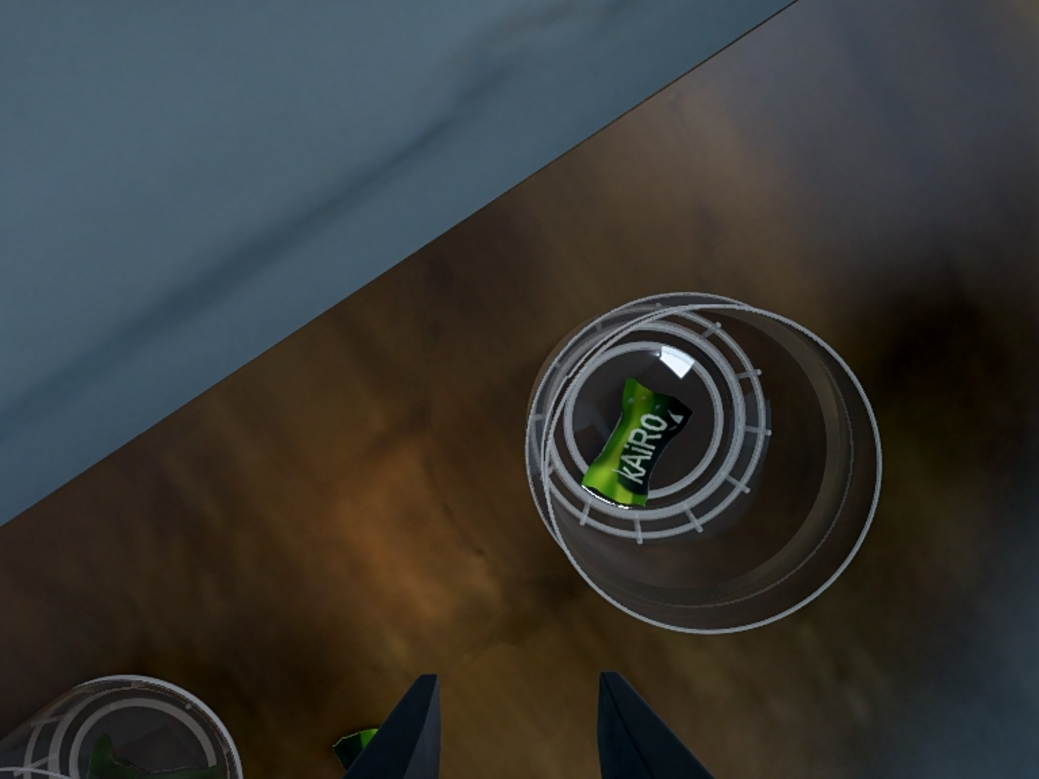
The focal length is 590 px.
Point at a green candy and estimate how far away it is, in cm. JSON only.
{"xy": [620, 482], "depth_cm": 22.2}
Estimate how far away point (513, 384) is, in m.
0.229
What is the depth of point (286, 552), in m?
0.236
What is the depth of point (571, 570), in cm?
23.5
